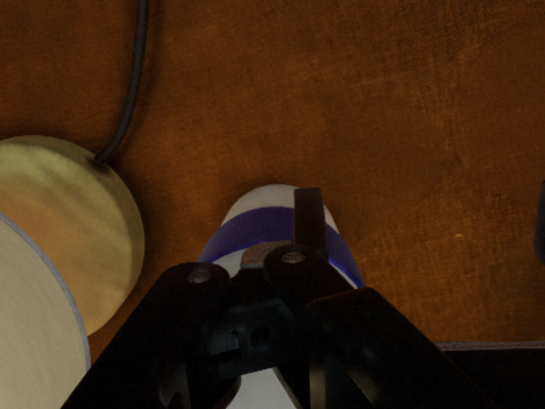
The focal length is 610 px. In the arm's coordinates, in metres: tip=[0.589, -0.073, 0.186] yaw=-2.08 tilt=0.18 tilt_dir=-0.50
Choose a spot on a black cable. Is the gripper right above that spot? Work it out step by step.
Black cable: at (141, 33)
Where the gripper would land: (365, 133)
Gap right in the picture ~ -0.115 m
Gap up in the picture ~ 0.058 m
Picture right, in the arm's axes = (cos(yaw), sin(yaw)) = (cos(-2.08), sin(-2.08)) = (-0.487, -0.873)
Picture up, in the arm's axes = (-sin(yaw), cos(yaw)) = (0.873, -0.487)
Move = gap right * picture right + gap up * picture up = -0.115 * (-0.487, -0.873) + 0.058 * (0.873, -0.487) = (0.107, 0.072) m
Target = tip + move = (0.589, -0.073) + (0.107, 0.072) = (0.696, -0.001) m
Distance to move = sqrt(0.107**2 + 0.072**2) = 0.129 m
Lined up (within 0.02 m)? 0.129 >= 0.02, so no
